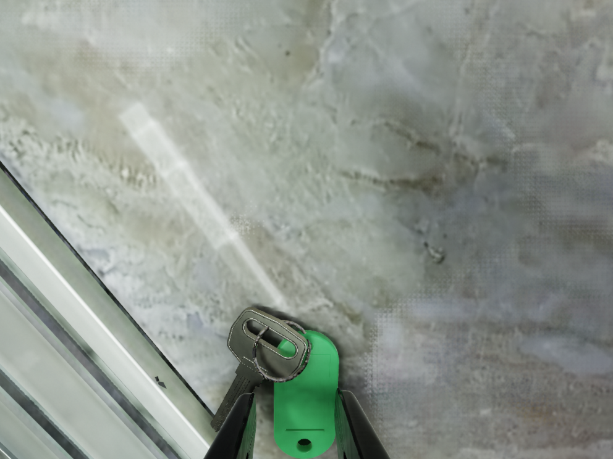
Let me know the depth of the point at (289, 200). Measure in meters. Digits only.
0.089
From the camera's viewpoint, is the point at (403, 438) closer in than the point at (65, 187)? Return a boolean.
False
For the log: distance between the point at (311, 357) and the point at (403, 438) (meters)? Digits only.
0.051
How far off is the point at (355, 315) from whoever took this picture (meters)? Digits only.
0.097
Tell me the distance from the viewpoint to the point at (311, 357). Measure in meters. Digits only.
0.096
